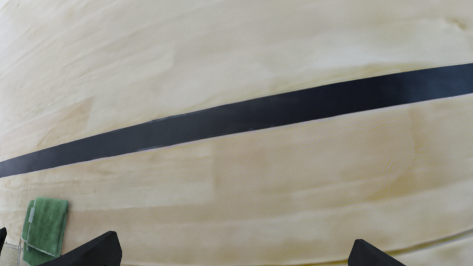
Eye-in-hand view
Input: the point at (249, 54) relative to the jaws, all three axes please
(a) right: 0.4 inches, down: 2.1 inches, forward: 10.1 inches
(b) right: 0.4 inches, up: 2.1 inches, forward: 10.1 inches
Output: (b)
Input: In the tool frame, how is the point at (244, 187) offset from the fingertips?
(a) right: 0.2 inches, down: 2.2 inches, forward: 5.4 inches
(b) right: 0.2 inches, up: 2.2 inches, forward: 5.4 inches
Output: (a)
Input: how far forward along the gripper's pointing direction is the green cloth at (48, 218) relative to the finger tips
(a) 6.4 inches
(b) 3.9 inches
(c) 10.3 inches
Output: (a)
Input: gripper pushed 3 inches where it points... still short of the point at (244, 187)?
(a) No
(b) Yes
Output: (b)
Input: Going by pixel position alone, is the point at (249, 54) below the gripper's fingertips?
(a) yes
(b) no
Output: (b)
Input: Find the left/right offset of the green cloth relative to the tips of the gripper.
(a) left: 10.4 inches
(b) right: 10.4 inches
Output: (a)
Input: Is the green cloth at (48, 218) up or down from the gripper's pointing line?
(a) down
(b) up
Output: (a)
